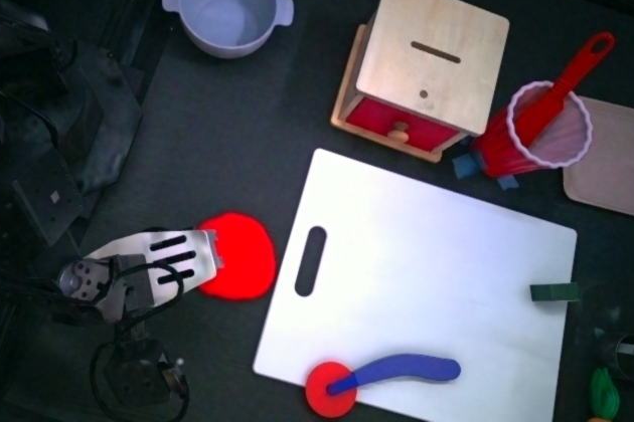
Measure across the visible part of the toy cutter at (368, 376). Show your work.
Real size ≈ 15.4 cm
Edge pixels: (306, 397), (433, 356)
Apparent size = √((433 − 306)² + (397 − 356)²) = 133 px
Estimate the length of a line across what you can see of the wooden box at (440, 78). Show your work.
Real size ≈ 18.7 cm
Edge pixels: (350, 51), (493, 94)
Apparent size = √((493 − 350)² + (94 − 51)²) = 149 px
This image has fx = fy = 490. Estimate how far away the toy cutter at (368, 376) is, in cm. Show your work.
Distance from the camera = focal length × real size ÷ apparent size = 490 × 15.4 ÷ 133 = 56.7 cm
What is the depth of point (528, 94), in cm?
56.3
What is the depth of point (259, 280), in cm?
56.1
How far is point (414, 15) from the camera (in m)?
0.540
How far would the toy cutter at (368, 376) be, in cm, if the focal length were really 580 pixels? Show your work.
Distance from the camera = focal length × real size ÷ apparent size = 580 × 15.4 ÷ 133 = 67.2 cm
